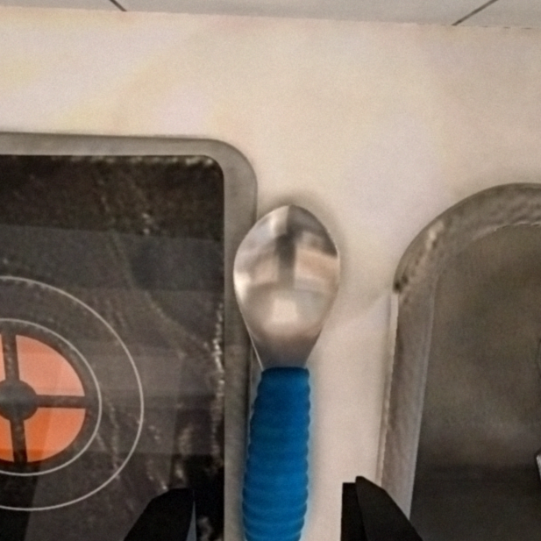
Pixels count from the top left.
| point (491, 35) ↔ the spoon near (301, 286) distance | 3.9 in. |
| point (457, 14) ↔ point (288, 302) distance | 3.9 in. |
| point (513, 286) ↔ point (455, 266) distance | 1.2 in. |
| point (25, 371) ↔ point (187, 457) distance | 2.5 in. |
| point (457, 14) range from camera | 5.3 in. |
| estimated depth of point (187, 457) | 7.1 in. |
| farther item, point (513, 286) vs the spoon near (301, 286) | Point (513, 286). |
